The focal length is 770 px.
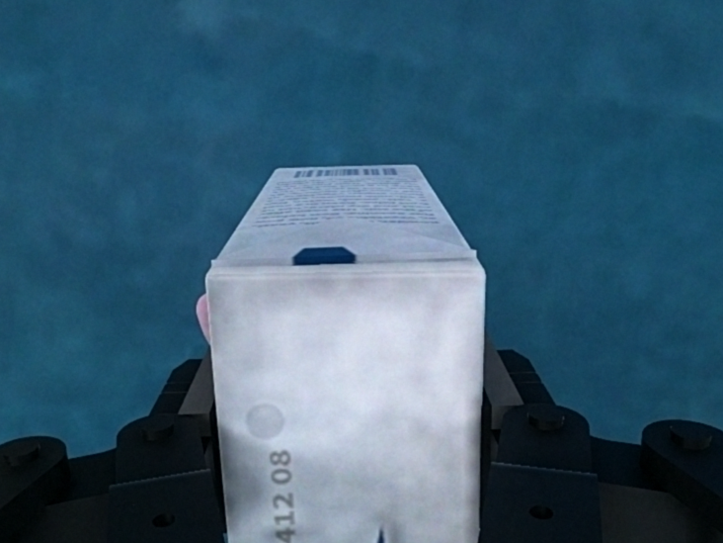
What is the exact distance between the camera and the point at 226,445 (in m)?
0.12

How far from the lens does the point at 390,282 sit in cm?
11.2

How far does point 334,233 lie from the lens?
0.409ft

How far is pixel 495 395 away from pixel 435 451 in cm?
1.3

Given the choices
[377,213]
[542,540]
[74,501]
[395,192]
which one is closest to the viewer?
[542,540]

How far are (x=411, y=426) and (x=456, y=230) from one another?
0.04 metres

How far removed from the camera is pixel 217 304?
112 mm

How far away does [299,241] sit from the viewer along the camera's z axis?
121 millimetres

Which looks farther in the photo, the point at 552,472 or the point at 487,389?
the point at 487,389

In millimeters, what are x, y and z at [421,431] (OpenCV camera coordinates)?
(9, 25, 120)

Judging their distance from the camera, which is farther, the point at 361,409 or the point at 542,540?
the point at 361,409

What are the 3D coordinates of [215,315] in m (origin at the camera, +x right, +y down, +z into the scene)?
(-0.022, 0.006, 0.113)

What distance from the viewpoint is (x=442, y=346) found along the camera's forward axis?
0.12m

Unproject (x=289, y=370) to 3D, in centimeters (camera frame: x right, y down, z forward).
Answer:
(-1.1, 1.5, 11.6)

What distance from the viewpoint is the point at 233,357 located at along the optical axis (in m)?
0.12

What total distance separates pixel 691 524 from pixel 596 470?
0.01 m

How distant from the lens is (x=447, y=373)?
0.383 feet

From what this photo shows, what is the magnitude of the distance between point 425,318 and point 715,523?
0.04 m

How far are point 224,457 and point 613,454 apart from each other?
0.191 ft

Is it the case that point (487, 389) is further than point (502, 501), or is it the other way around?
point (487, 389)

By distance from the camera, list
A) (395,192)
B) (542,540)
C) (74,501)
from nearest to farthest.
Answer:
(542,540) → (74,501) → (395,192)

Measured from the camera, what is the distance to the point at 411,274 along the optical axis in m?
0.11

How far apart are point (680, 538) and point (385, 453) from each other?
0.04 m
